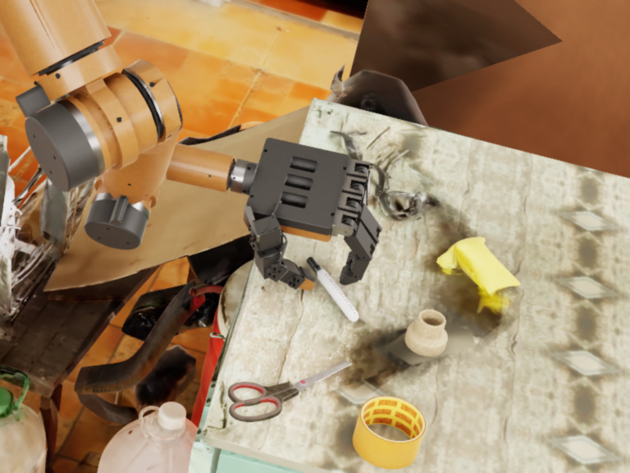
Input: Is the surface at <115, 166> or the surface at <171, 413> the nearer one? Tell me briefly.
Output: The surface at <115, 166>, I think.
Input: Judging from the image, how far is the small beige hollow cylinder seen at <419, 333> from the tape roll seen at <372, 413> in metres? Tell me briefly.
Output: About 0.18 m, straight-line.
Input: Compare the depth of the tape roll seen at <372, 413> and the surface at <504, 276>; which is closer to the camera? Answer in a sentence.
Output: It's the tape roll seen at <372, 413>.
